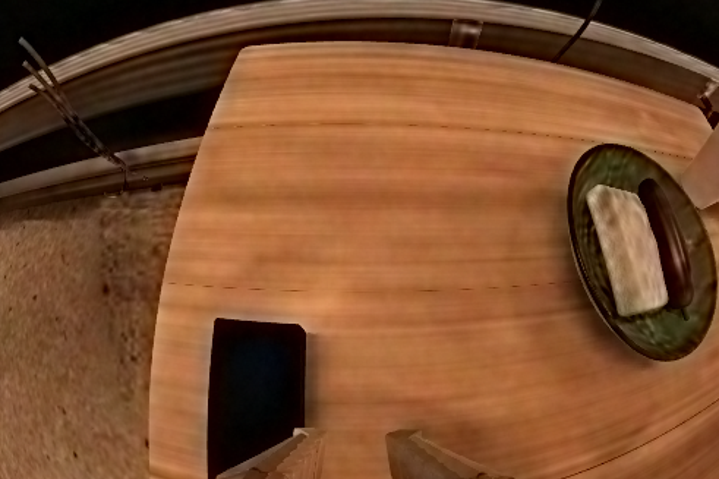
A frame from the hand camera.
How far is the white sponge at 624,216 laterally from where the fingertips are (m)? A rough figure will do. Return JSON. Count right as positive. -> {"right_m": 0.21}
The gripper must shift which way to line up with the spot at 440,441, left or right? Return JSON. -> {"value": "right"}
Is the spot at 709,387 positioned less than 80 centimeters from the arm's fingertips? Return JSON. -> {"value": true}
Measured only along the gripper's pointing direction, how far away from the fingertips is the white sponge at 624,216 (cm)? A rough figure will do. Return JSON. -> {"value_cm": 9}
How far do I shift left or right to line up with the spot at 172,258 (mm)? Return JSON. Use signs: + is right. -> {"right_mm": -159}
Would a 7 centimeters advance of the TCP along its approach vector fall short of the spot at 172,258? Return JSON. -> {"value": true}
